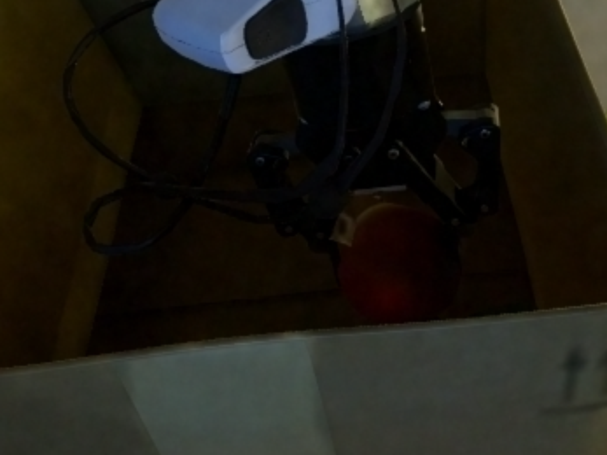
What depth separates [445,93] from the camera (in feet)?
2.508

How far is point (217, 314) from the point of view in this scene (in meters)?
0.686

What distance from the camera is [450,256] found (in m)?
0.495

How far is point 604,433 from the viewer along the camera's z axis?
0.337 m

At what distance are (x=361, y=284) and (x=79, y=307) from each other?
19.3 centimetres

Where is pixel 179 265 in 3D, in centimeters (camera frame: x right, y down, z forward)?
(-10.4, 3.3, 73.2)

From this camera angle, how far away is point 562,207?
44.8 centimetres

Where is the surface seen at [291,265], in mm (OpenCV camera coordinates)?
(-9, 32, 709)

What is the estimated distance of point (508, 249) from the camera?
0.679m

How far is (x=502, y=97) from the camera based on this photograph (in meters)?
0.640

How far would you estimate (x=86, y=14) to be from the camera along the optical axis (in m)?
0.721

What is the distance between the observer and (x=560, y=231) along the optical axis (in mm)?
456

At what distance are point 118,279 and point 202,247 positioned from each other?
0.244ft

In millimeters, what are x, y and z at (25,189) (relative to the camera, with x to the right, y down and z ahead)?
(-171, -22, 553)
